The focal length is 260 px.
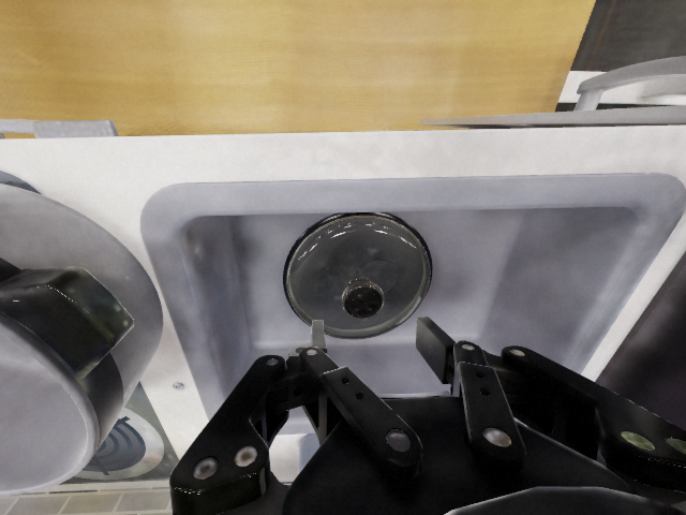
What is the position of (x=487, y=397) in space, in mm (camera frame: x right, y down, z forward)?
(44, 44, 86)

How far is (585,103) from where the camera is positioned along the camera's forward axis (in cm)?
23.4

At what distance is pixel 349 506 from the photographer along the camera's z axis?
0.187 ft

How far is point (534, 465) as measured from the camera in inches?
2.77

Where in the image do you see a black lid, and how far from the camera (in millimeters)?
(349,260), 190 millimeters

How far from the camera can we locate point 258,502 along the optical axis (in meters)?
0.06

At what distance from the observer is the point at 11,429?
0.11 meters

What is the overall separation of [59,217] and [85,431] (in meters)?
0.10

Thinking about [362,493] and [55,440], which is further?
[55,440]

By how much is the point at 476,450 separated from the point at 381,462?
0.082 feet

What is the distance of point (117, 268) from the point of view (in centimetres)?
9.9

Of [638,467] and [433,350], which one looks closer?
[638,467]

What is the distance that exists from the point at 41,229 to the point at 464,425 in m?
0.15

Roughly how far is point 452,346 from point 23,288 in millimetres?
158

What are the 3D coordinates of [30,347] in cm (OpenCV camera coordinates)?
(-8.8, 2.5, 6.4)

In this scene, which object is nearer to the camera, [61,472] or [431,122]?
[61,472]

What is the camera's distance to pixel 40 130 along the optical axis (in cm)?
12.8

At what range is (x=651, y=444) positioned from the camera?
7.7 centimetres
